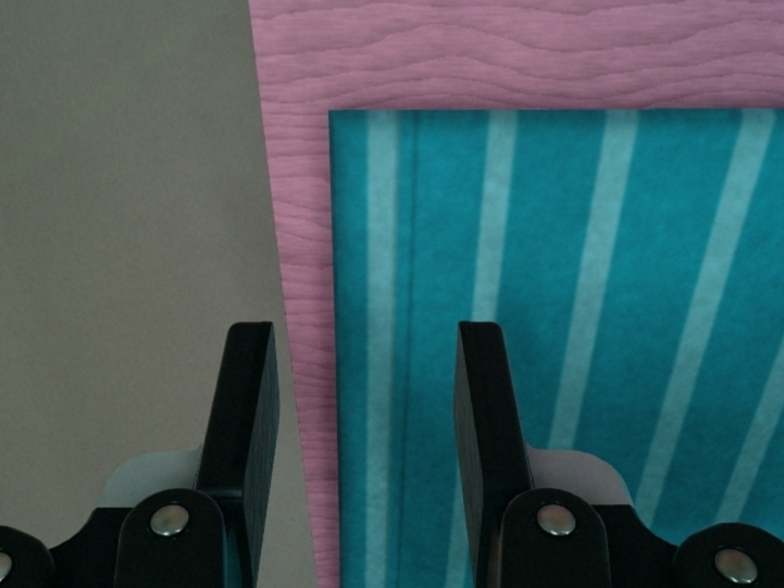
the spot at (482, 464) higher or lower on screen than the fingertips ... lower
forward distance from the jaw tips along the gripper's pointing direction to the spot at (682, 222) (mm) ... 53
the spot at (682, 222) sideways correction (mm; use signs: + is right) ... 73
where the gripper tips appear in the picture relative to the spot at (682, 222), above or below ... below
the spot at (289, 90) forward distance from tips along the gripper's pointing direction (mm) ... 58
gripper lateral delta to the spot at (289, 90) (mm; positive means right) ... -16
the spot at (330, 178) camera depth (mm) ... 178
